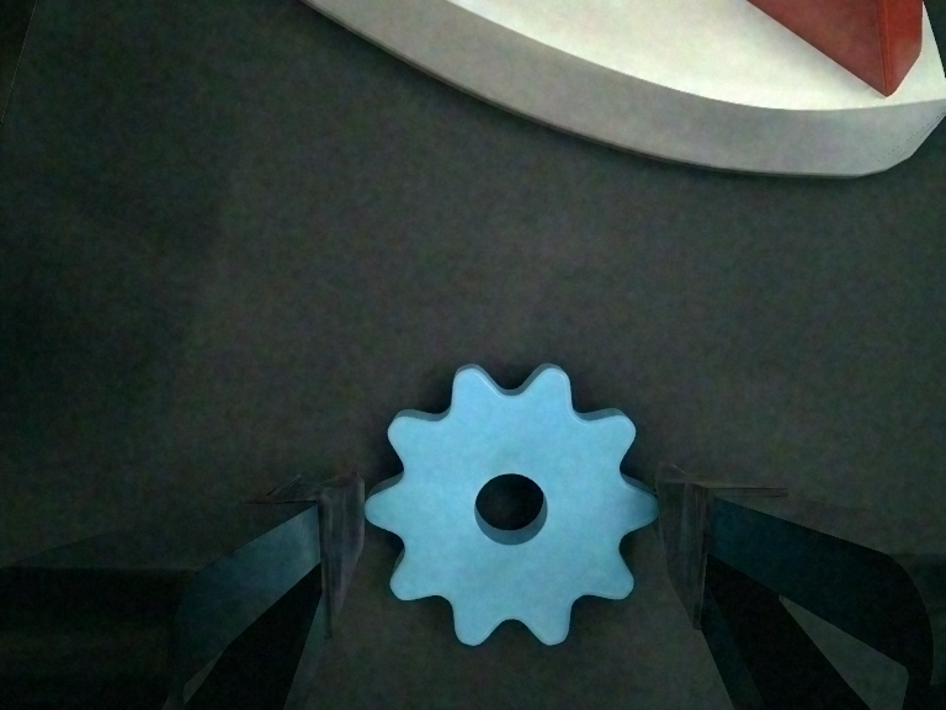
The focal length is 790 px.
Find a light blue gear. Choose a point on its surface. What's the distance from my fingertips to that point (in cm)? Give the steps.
Where the fingertips would meet: pixel (505, 483), depth ≈ 15.0 cm
Light blue gear: pixel (467, 444), depth ≈ 14.4 cm
Forward = object depth - fingertip depth = 14.4 - 15.0 = -0.6 cm
Right of the fingertips ≈ -0.7 cm
Down from the fingertips ≈ -0.8 cm
Straight-line distance = √(forward² + right² + down²) = √((-0.6)² + (-0.7)² + (-0.8)²) = 1.2 cm
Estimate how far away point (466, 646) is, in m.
0.162
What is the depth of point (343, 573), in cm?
13.0
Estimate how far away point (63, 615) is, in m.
0.071
